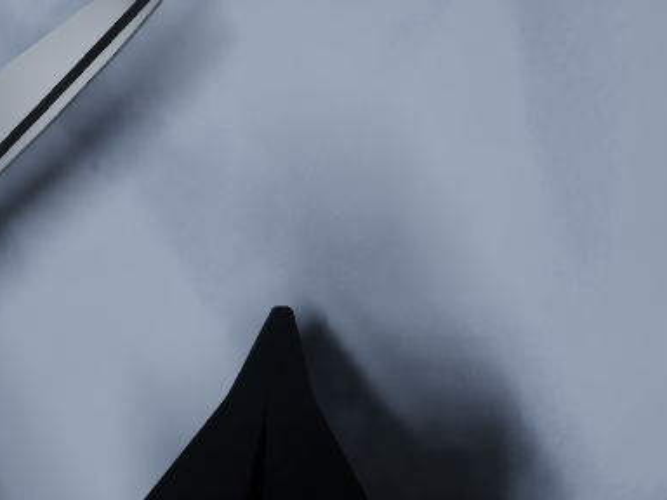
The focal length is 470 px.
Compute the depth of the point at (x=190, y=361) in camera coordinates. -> 13.5 cm.
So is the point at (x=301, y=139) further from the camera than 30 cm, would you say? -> Nope.
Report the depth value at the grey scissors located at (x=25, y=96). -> 10.6 cm.
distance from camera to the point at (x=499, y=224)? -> 13.7 cm.
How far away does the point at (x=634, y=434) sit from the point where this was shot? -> 13.1 cm.
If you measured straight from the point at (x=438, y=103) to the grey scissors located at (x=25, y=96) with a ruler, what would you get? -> 10.7 cm.
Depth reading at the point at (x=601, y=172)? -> 13.8 cm.
